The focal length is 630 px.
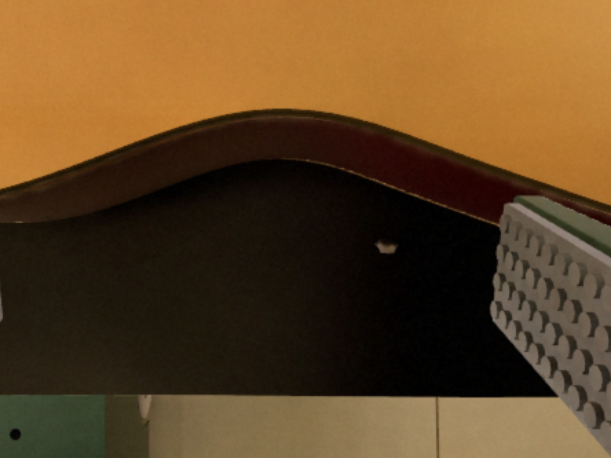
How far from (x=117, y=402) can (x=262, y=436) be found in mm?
328

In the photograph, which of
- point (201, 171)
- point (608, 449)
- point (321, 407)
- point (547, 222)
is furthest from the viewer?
point (321, 407)

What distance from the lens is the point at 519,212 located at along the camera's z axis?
105 mm

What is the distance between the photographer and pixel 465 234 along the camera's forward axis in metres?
0.267

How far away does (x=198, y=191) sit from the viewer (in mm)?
261

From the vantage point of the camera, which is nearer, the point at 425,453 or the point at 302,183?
the point at 302,183

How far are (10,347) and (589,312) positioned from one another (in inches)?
9.28

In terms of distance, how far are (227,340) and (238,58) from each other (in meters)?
0.128

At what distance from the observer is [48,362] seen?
0.254 meters

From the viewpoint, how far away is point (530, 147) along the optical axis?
0.583 feet

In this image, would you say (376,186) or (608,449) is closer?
(608,449)

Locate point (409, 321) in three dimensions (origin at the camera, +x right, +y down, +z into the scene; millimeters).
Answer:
(42, 38, 264)

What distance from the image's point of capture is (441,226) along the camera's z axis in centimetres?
26.7

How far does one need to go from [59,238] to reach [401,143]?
0.497 feet

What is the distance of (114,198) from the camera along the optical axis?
0.234 m

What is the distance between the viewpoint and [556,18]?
0.181 metres

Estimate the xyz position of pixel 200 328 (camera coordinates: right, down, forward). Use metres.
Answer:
(-0.044, 0.041, 0.259)

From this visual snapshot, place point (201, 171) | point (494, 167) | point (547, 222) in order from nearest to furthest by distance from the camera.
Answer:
point (547, 222), point (494, 167), point (201, 171)

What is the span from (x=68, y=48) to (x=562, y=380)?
147 millimetres

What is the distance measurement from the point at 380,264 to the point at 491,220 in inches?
1.84

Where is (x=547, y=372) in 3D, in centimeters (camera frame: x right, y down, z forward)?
(3.4, 2.0, 9.3)

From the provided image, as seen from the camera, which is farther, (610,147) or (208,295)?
(208,295)

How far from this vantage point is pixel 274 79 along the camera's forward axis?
0.569 ft
